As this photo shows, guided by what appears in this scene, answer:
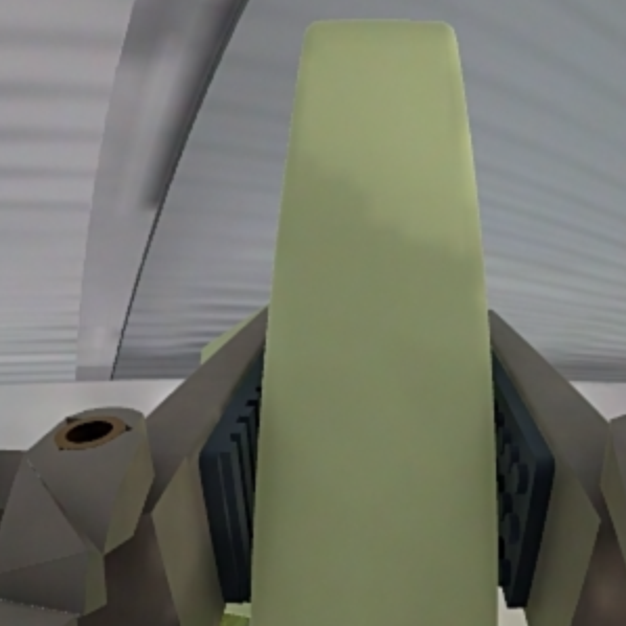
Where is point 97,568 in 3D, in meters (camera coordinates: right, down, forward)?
(-0.012, 0.014, 0.028)

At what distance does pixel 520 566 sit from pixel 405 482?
1.5 centimetres

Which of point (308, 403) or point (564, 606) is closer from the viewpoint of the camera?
point (564, 606)

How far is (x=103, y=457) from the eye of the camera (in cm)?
3.7

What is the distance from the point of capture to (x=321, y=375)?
63 millimetres

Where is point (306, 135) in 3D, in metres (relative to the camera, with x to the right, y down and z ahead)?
(-0.001, -0.026, 0.080)

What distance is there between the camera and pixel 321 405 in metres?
0.06

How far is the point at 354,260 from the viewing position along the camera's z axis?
0.07 m

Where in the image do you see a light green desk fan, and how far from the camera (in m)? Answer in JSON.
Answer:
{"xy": [354, 302], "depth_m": 0.066}

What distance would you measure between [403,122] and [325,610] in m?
0.07

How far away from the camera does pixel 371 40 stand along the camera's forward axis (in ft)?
0.29

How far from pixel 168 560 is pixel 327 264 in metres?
0.04

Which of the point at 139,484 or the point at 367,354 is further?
the point at 367,354

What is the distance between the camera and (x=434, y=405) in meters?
0.06

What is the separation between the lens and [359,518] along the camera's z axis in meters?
0.06

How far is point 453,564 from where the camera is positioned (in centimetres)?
5.2
